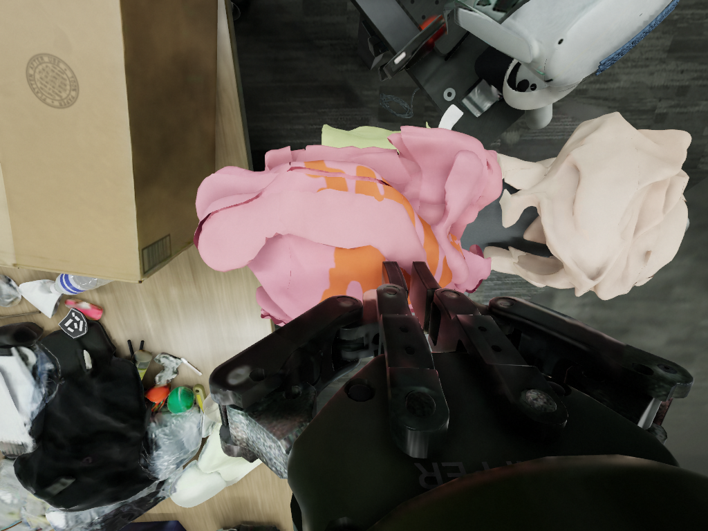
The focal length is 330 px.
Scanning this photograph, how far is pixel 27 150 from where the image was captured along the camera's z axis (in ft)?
1.23

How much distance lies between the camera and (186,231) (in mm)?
553

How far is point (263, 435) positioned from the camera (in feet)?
0.26

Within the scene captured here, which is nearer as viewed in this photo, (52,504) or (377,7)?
(377,7)

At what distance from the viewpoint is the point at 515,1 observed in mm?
334

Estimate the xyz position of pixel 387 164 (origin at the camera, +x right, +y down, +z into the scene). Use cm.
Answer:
(1.9, -5.6, 18.2)

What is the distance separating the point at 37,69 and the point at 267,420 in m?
0.48

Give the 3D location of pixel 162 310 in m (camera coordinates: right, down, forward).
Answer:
(-0.443, 0.105, 0.753)

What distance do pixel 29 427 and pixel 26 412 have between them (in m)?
0.04

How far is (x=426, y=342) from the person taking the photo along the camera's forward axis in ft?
0.29

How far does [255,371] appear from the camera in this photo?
88mm

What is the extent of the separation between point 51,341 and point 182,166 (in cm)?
59.9

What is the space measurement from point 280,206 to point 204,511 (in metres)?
1.26

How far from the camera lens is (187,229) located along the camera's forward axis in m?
0.55

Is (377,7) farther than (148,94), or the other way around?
(377,7)

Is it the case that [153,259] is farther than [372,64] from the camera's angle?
No

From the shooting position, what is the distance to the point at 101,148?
14.83 inches

